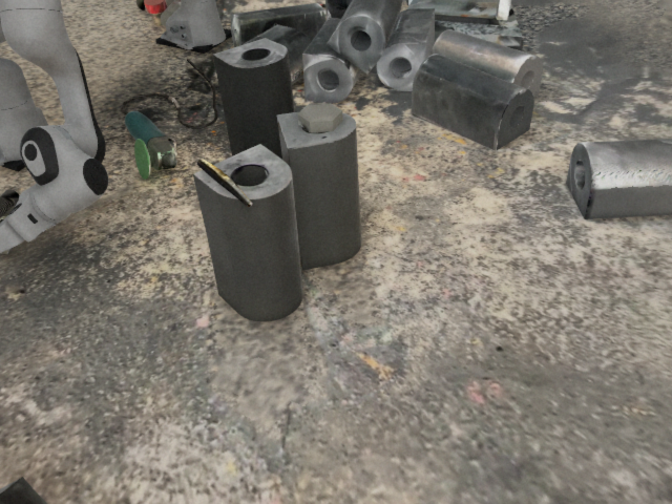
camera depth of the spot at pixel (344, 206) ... 1.35 meters
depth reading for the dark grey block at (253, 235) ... 1.17 meters
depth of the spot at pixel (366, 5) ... 1.88 meters
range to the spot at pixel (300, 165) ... 1.26 meters
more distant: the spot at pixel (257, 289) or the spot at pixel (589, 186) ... the spot at pixel (589, 186)
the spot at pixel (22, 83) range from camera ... 1.70 meters
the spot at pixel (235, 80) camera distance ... 1.53 meters
